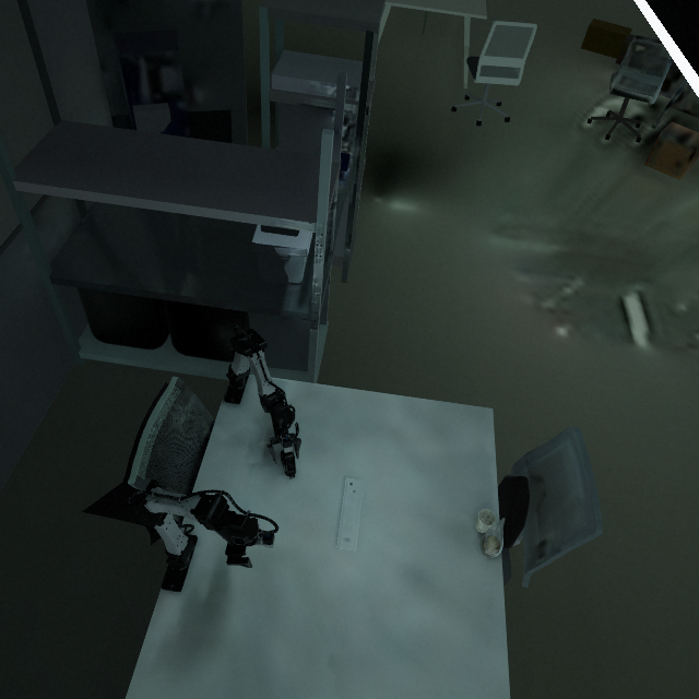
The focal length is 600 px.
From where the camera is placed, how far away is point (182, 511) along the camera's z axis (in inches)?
66.22

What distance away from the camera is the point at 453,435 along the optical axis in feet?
8.39

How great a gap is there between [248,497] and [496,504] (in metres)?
0.97

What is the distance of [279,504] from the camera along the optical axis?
89.46 inches

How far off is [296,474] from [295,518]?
18.5cm

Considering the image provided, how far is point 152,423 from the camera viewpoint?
2207mm

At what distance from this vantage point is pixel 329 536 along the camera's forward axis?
2.20 meters

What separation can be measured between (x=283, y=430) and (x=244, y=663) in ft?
2.55

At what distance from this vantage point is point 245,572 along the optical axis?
2088 millimetres

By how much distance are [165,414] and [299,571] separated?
767 millimetres

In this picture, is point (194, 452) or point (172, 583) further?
point (194, 452)

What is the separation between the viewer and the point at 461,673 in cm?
193.5

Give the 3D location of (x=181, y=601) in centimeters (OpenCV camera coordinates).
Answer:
(-56.2, 84.4, 200.6)

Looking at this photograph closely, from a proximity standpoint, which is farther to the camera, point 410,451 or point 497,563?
point 410,451

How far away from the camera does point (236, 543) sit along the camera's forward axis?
1.70m

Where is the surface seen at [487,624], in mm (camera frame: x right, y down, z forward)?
(473, 939, 2045)

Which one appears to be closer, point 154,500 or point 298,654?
point 154,500
